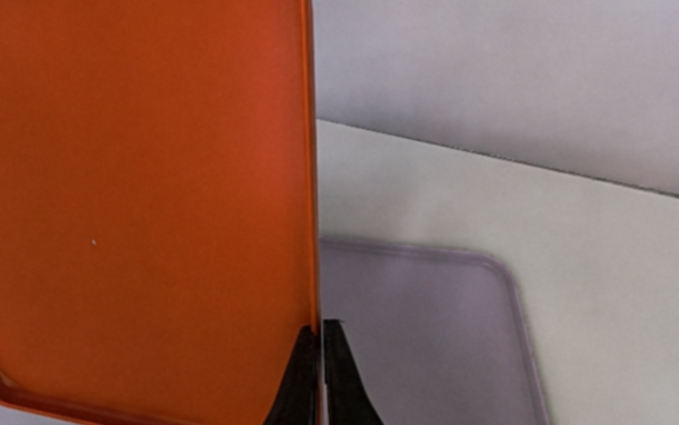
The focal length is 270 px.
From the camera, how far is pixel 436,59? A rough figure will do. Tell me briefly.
I'd say 38 cm.

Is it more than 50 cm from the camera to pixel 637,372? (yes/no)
no

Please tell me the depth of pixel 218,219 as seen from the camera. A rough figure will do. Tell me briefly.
The camera is 9 cm from pixel 218,219.

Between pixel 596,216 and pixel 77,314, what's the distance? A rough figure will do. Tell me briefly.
Roughly 48 cm in a straight line.

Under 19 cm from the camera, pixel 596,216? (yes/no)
no

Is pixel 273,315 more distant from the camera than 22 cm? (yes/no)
no

